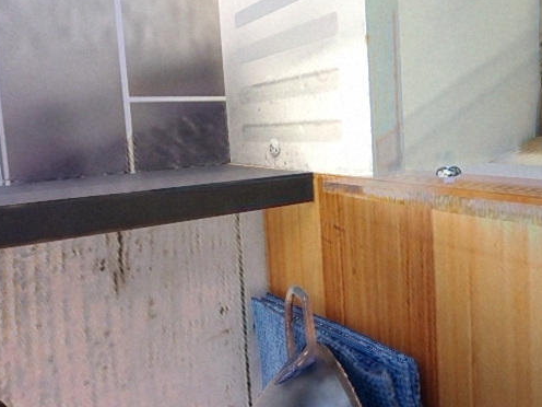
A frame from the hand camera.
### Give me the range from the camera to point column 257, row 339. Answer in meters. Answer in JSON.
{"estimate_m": 0.225}

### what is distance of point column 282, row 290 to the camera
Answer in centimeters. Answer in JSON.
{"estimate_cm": 21.7}

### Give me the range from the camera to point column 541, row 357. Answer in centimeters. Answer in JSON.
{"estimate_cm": 10.2}

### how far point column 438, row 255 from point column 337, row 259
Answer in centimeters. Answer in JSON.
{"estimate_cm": 5.2}

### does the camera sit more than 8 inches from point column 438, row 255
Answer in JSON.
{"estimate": false}

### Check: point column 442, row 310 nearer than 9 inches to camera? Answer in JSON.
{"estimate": true}

